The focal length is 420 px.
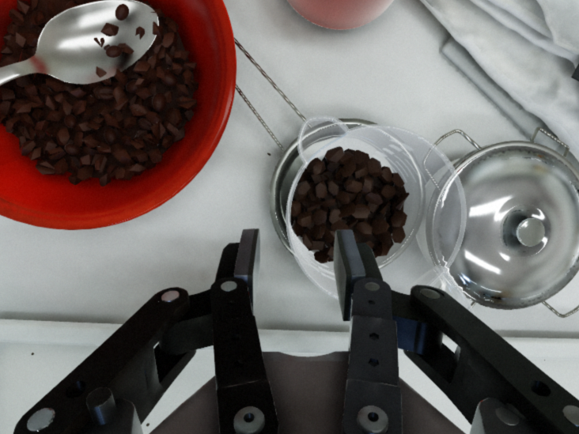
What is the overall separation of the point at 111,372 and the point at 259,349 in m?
0.04

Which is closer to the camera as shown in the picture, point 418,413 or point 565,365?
point 418,413

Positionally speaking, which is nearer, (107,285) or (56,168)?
(56,168)

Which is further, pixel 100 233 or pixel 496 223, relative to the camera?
pixel 100 233

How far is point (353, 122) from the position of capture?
24.7cm

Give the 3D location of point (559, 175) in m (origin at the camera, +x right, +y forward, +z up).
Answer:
(0.152, 0.236, 0.024)

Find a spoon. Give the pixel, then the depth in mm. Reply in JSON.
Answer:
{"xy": [67, 47], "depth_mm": 229}

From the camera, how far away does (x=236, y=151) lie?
266mm

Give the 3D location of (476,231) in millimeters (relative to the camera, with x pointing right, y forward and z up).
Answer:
(102, 230, -8)

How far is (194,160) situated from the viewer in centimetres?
21.2

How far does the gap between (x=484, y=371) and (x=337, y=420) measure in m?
0.04

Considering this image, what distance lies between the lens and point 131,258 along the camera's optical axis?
266 mm

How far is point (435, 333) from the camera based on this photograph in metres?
0.13

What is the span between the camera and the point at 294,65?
265 mm

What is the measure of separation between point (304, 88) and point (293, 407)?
210 millimetres

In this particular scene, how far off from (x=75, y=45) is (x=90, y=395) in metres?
0.20

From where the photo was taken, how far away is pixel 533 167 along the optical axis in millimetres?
233

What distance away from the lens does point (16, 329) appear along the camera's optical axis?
0.764 ft
